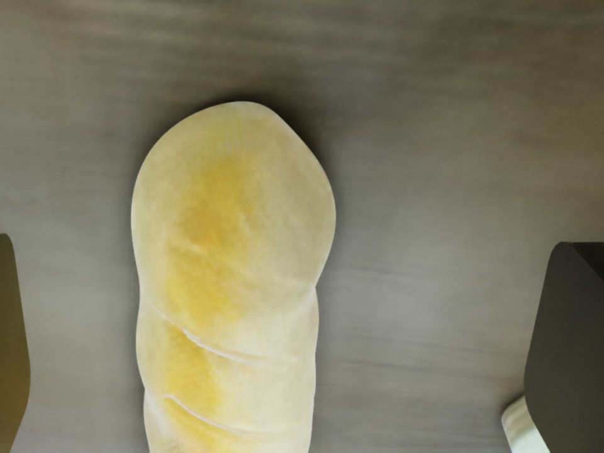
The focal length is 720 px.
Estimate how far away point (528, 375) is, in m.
0.081
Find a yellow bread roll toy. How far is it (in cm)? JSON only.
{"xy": [207, 236], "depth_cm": 9.4}
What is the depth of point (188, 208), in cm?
9.3
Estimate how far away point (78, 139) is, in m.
0.110
